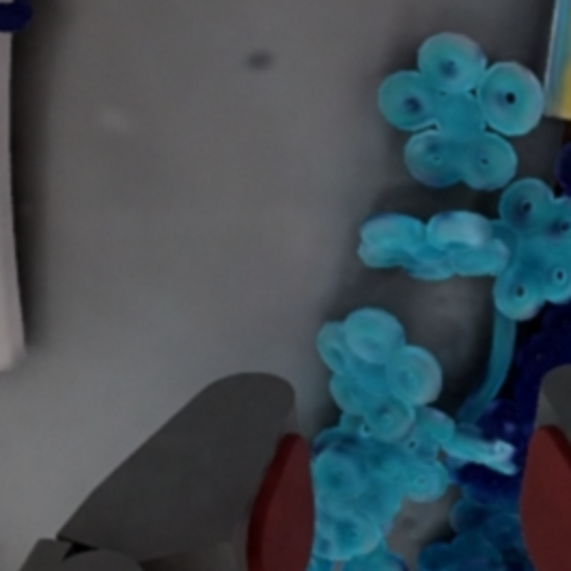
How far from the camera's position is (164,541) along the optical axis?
7.7 cm

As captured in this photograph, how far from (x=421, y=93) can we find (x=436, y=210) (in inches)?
1.34

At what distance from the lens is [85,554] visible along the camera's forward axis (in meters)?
0.073

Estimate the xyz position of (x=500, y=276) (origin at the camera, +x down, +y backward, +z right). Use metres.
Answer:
(-0.003, -0.147, 0.055)

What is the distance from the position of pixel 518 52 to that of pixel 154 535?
0.463 ft

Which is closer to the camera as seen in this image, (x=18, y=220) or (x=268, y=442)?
(x=268, y=442)

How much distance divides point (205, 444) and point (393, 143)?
87 mm

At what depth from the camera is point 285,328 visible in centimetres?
15.3

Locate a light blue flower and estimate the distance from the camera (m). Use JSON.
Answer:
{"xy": [375, 354], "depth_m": 0.140}

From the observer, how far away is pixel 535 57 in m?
0.143

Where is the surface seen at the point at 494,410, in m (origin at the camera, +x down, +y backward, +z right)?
(0.036, -0.161, 0.060)

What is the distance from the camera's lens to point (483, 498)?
0.166m

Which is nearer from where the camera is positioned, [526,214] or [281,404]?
[281,404]

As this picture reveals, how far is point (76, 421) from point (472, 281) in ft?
0.375

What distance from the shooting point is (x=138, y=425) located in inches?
5.99

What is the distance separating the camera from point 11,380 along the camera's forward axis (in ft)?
0.462

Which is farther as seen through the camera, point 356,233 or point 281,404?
point 356,233

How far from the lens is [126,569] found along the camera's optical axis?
70mm
